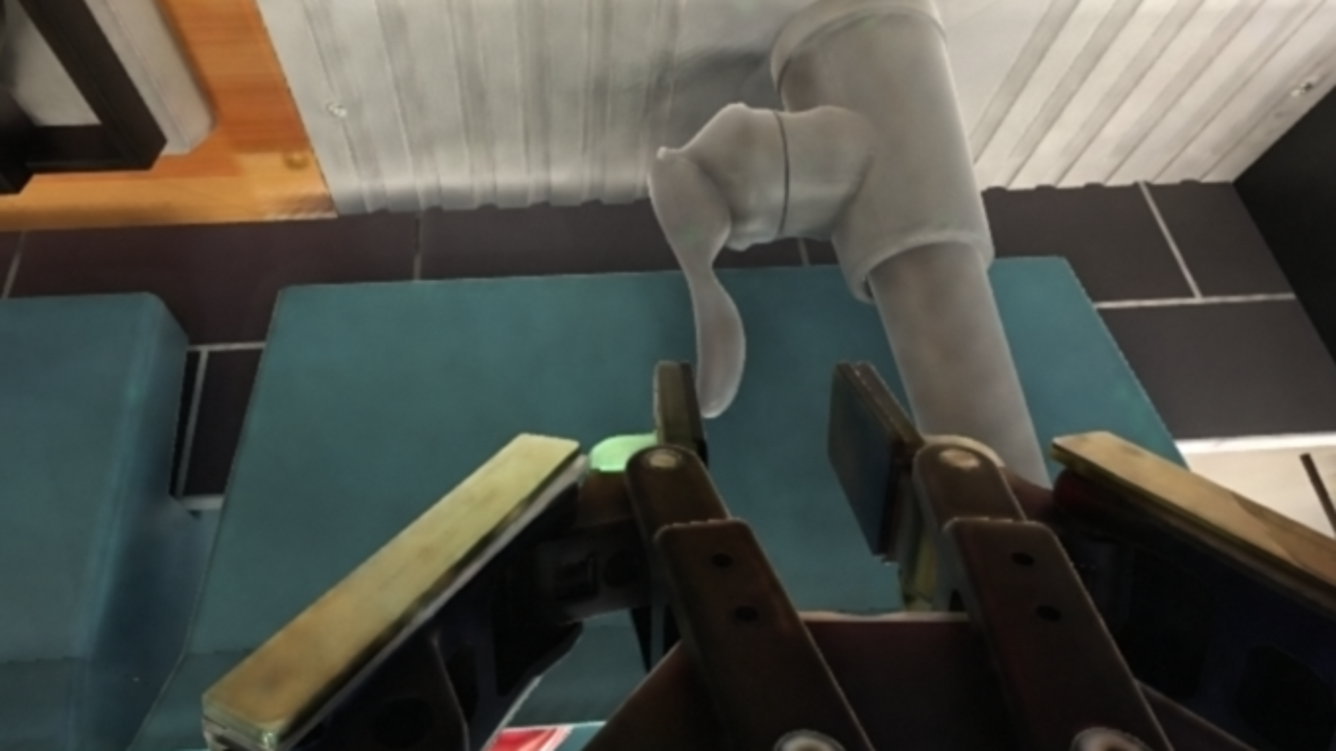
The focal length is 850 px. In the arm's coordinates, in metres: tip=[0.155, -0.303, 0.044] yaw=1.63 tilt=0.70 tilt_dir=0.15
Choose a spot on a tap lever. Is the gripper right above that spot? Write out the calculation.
Tap lever: at (746, 208)
Where the gripper would land: (687, 18)
Error right in the image ≈ 0.007 m
Error up in the image ≈ -0.006 m
Image right, in the arm's axes = (cos(yaw), sin(yaw)) = (cos(1.63), sin(1.63)) = (-0.059, 0.998)
Image up, in the arm's axes = (-sin(yaw), cos(yaw)) = (-0.998, -0.059)
Move = error right × image right + error up × image up = 0.007 × (-0.059, 0.998) + (-0.006) × (-0.998, -0.059) = (0.006, 0.007) m
New position = tip + move = (0.155, -0.303) + (0.006, 0.007) = (0.161, -0.296) m
Distance to move = √(0.006² + 0.007²) = 0.009 m
Lined up (within 0.02 m)? 0.009 < 0.02, so yes
